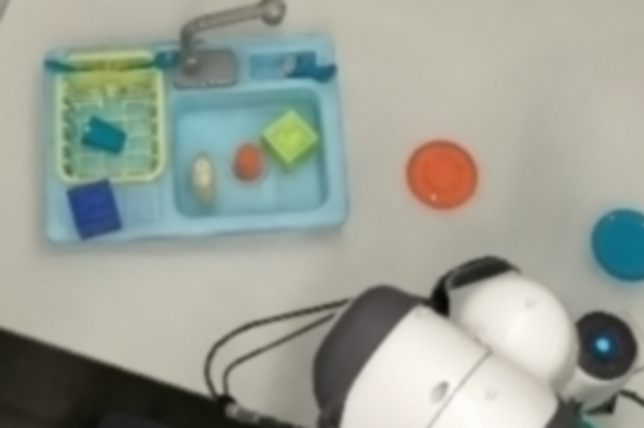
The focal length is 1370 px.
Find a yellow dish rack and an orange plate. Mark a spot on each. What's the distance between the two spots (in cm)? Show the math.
Yellow dish rack: at (155, 101), depth ≈ 180.5 cm
Orange plate: at (450, 186), depth ≈ 186.7 cm
Gap across the image ≈ 41.2 cm
Depth gap = 186.7 − 180.5 = 6.2 cm
Total distance = √(gap across the image² + depth gap²) = √(41.2² + 6.2²) = 41.7 cm
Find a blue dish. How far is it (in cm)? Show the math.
Position in the image: (619, 253)
Opposite edges: (628, 209), (628, 282)
Size in pixels = 282 − 209 = 73 px
Physical size ≈ 9.9 cm
Depth = focal length × physical size / size in pixels = 1370 × 9.9 / 73 = 185.8 cm
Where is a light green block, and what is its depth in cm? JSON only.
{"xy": [288, 153], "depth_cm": 179.5}
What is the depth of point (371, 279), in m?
1.82
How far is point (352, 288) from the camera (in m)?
1.81
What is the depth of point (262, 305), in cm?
180.3
